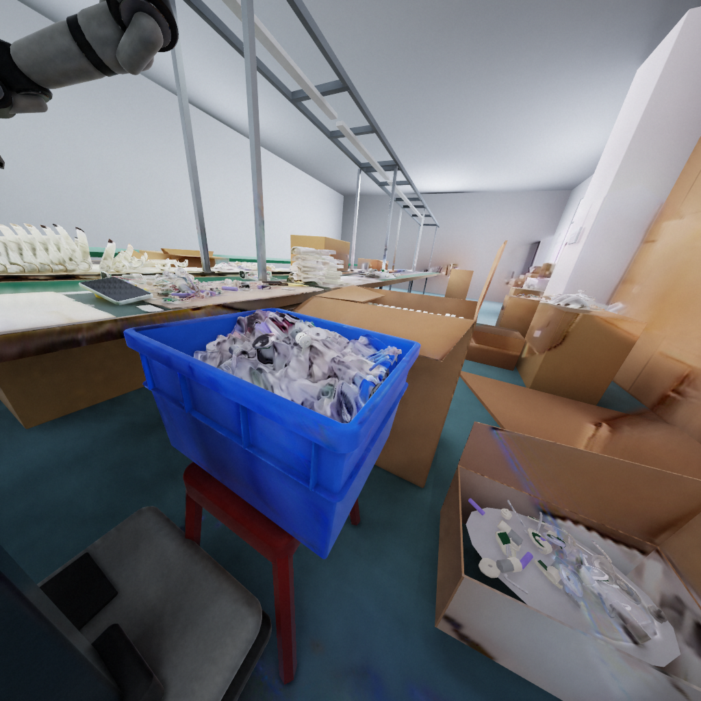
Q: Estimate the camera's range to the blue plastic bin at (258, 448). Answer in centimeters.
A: 35.2
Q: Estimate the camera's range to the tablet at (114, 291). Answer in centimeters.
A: 54.7
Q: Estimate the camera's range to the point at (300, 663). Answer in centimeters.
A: 53.3
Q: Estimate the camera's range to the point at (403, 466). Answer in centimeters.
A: 99.1
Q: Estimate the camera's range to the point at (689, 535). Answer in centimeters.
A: 54.8
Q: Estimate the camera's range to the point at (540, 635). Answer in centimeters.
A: 47.7
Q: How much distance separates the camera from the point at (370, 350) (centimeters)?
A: 49.5
